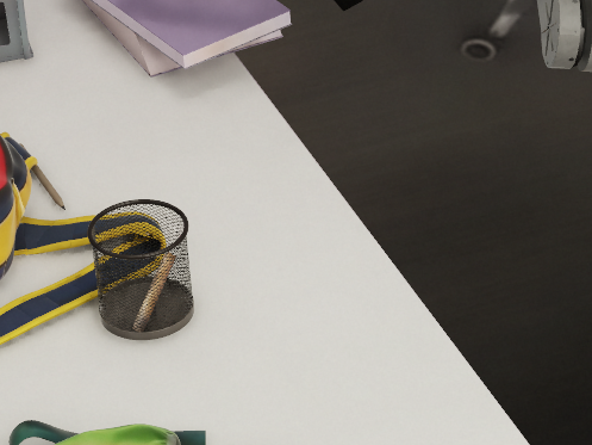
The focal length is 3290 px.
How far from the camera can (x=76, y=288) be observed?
10.005 feet

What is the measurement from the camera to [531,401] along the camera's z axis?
4.037 m

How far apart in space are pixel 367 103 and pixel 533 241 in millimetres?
413

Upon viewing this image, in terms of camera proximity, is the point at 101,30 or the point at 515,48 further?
the point at 515,48

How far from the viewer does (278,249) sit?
3091 millimetres

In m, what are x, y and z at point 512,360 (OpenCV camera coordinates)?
(0.271, 0.173, 4.106)

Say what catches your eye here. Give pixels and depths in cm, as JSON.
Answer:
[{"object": "grey file rack", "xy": [6, 34], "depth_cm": 342.8}, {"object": "purple book", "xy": [191, 30], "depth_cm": 330.9}, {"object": "black mesh pen holder", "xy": [169, 304], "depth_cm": 302.5}]

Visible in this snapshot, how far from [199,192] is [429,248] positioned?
1.170m

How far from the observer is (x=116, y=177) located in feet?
10.527

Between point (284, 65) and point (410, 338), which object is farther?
point (284, 65)

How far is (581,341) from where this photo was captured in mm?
4129

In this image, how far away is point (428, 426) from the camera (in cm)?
286.0

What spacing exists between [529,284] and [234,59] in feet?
3.178

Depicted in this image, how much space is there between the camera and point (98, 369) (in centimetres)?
295.7

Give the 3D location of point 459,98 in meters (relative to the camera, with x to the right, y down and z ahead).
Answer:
(0.229, -0.174, 4.608)

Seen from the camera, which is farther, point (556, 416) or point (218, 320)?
point (556, 416)

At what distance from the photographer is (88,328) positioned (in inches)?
118.43

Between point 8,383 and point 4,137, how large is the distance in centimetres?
34.6
